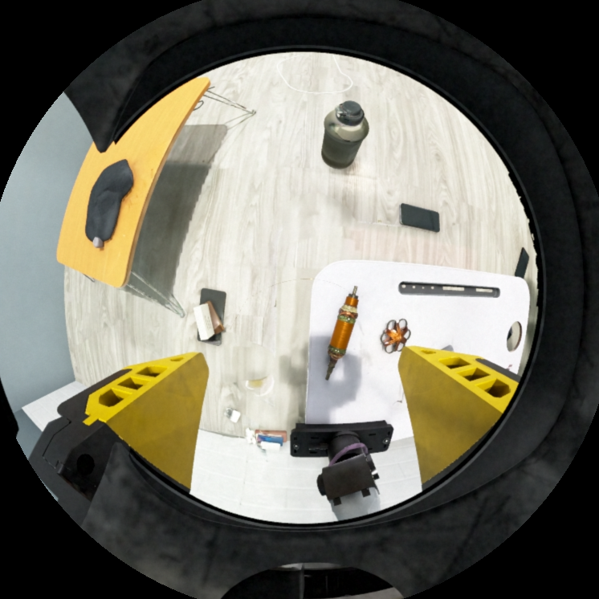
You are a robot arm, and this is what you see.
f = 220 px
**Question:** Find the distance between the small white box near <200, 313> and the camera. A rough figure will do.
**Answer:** 53 centimeters

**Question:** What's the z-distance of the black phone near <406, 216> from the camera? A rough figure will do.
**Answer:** 57 centimeters

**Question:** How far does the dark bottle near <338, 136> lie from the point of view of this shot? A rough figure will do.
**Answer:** 40 centimeters

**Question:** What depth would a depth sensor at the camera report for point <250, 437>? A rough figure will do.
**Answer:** 61 centimeters

